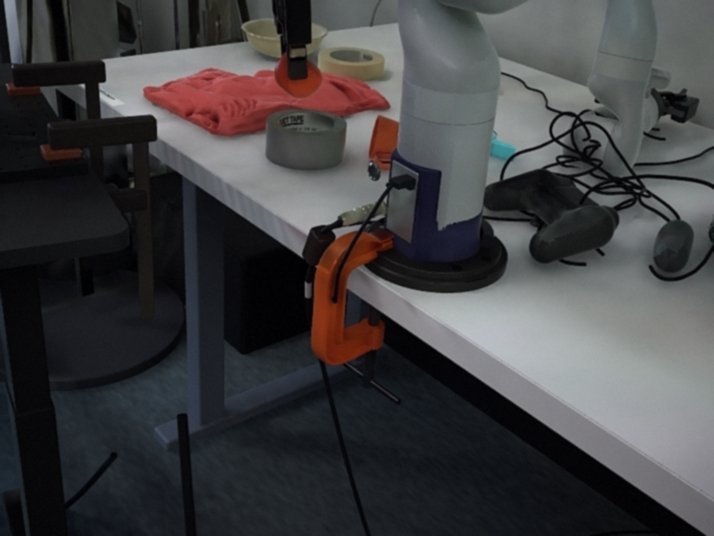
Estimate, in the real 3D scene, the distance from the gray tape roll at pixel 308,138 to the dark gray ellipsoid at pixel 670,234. approximately 44.2 cm
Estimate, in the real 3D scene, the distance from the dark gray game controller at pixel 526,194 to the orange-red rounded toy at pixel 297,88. approximately 28.9 cm
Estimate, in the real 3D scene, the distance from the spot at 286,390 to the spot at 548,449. approximately 58.4 cm
